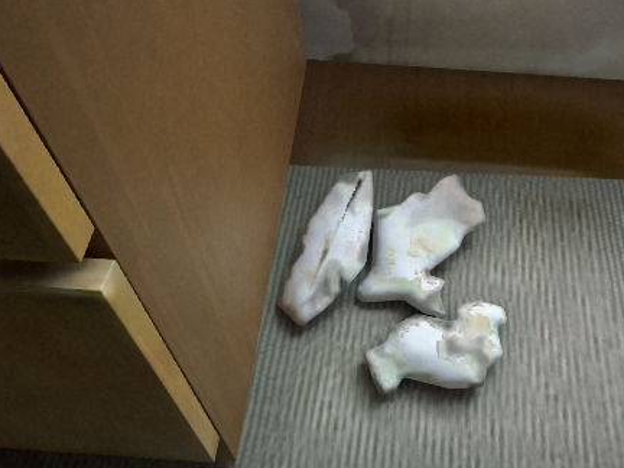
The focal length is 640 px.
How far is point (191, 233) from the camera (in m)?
0.366
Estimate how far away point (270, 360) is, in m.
0.531
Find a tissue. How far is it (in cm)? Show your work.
Position in the image: (416, 358)
Opposite edges: (367, 352), (499, 342)
Size in pixels = √((499 − 367)² + (352 − 342)²) = 132 px
Real size ≈ 10.6 cm
Distance = focal length × real size / size in pixels = 640 × 10.6 / 132 = 51.4 cm
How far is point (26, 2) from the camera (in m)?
0.204
